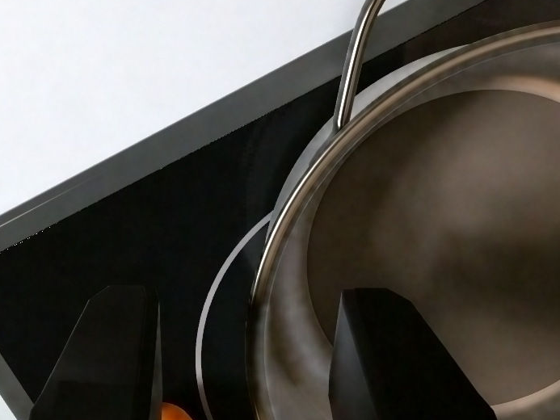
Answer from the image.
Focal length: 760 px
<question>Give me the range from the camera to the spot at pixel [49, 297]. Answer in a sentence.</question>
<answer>From the lens, the spot at pixel [49, 297] is about 19.4 cm away.</answer>
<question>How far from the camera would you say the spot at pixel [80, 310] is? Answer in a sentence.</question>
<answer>The spot at pixel [80, 310] sits 19.6 cm from the camera.</answer>
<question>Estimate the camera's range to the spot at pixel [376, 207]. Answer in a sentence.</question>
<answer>Relative to the camera, the spot at pixel [376, 207] sits at a depth of 19.4 cm.</answer>
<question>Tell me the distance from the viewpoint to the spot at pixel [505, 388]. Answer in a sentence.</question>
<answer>The estimated depth of the spot at pixel [505, 388] from the camera is 21.0 cm.</answer>
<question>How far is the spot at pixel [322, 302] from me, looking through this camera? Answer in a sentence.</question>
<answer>The camera is separated from the spot at pixel [322, 302] by 19.9 cm.</answer>
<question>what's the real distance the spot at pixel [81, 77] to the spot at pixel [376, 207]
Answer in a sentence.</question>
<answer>The spot at pixel [376, 207] lies at a distance from the spot at pixel [81, 77] of about 8.0 cm.</answer>
